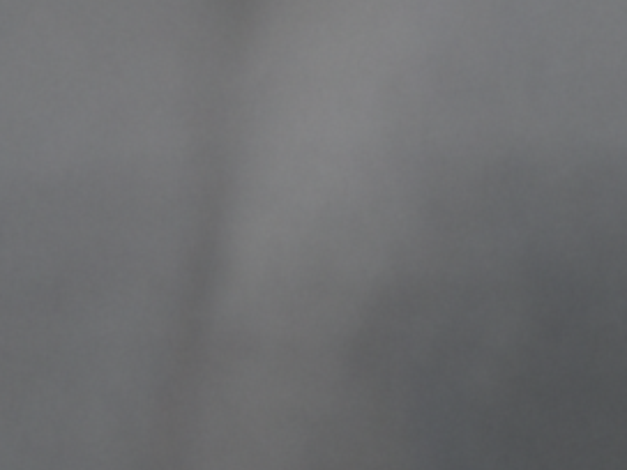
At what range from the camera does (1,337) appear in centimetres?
7.5

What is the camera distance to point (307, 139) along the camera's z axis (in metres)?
0.073

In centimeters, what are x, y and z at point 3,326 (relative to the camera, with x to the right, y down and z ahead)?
(-1.2, 0.3, 7.5)

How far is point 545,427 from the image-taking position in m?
0.078

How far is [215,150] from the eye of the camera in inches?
2.89

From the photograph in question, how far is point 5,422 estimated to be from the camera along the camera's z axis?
0.250 ft

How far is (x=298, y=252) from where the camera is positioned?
0.244ft

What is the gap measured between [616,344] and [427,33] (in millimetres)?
15

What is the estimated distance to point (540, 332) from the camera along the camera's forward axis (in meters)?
0.077

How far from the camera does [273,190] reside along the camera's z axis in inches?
2.89

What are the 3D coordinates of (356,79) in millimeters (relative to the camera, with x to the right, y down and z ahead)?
(2, -6, 72)

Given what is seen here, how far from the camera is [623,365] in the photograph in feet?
0.256

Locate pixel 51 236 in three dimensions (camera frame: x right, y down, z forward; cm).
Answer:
(-1.0, 0.0, 7.4)

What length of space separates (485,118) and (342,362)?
0.036 ft
